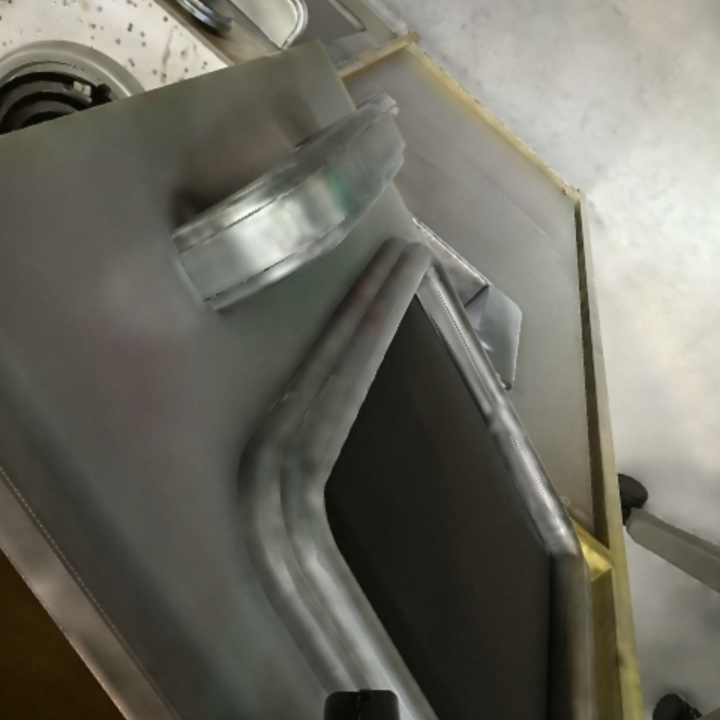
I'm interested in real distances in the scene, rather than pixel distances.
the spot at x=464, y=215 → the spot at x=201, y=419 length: 52cm.
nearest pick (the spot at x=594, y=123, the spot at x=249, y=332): The spot at x=249, y=332.
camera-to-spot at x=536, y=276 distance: 66cm.
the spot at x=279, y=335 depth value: 20cm.
